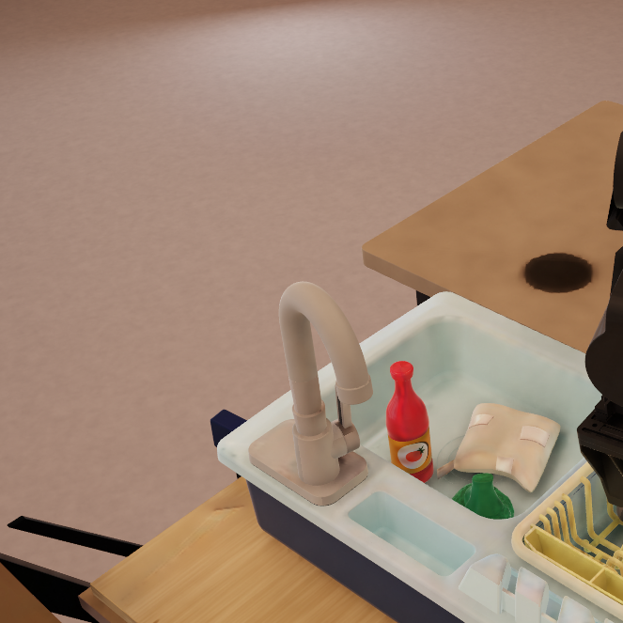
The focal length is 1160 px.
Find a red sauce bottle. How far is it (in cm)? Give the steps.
Pixel: (417, 453)
Opposite edges: (386, 424), (429, 420)
Size in the image = √((429 - 386)² + (424 - 420)²) = 43 px
Actual size ≈ 3.3 cm
Distance = focal length × actual size / size in the image = 1160 × 3.3 / 43 = 89.0 cm
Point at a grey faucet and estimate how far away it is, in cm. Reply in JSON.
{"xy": [275, 464], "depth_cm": 83.1}
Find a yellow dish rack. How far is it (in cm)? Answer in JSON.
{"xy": [559, 567], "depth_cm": 74.9}
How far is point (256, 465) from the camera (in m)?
0.84
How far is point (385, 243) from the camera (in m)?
1.29
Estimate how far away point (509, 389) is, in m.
0.97
